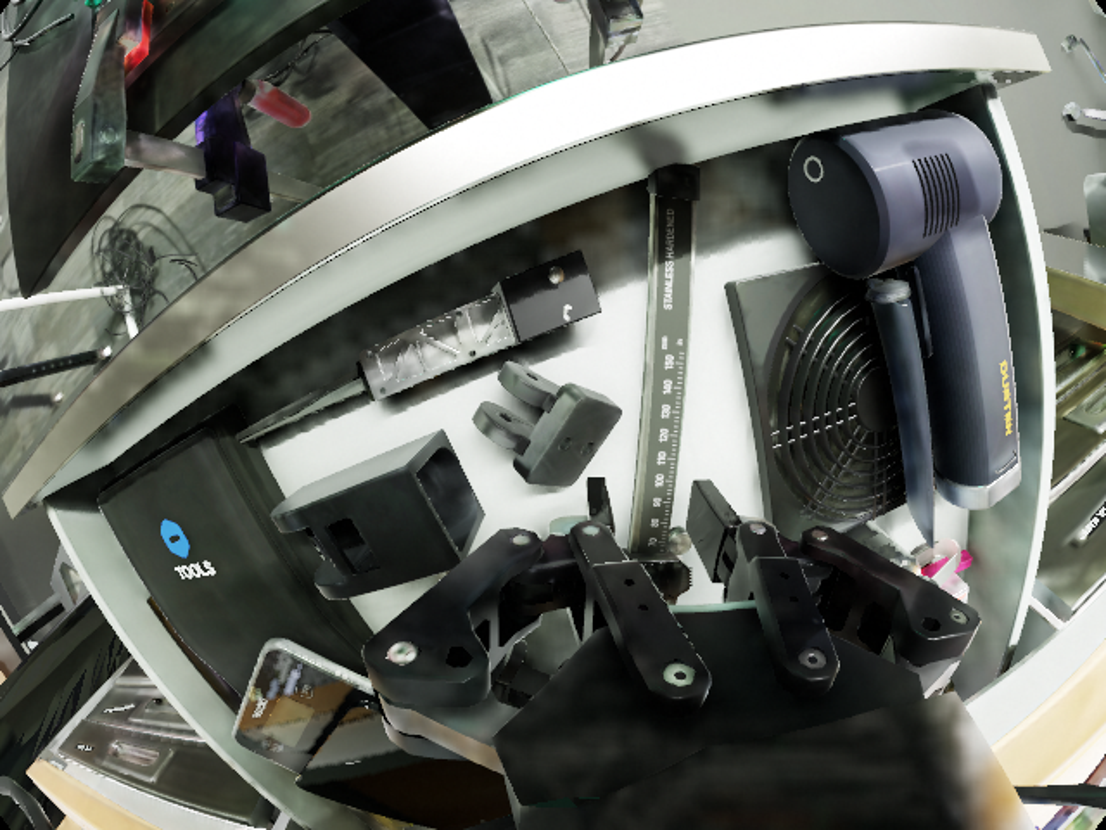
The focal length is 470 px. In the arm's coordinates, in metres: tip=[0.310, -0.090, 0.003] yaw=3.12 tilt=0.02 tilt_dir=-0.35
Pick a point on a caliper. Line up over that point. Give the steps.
Caliper: at (662, 360)
Where the gripper would land: (638, 476)
Offset right in the picture ≈ 0.006 m
Offset up in the picture ≈ 0.048 m
Picture right, in the arm's axes = (cos(yaw), sin(yaw)) = (cos(3.12), sin(3.12)) = (-1.000, 0.022)
Picture up, in the arm's axes = (-sin(yaw), cos(yaw)) = (-0.022, -1.000)
Move = offset right · picture right + offset up · picture up = 0.006 · (-1.000, 0.022) + 0.048 · (-0.022, -1.000) = (-0.007, -0.048) m
Goal = tip + move = (0.310, -0.090) + (-0.007, -0.048) = (0.303, -0.138) m
Distance to move = √((-0.007)² + (-0.048)²) = 0.049 m
Already lined up (within 0.02 m)? 0.049 ≥ 0.02, so no
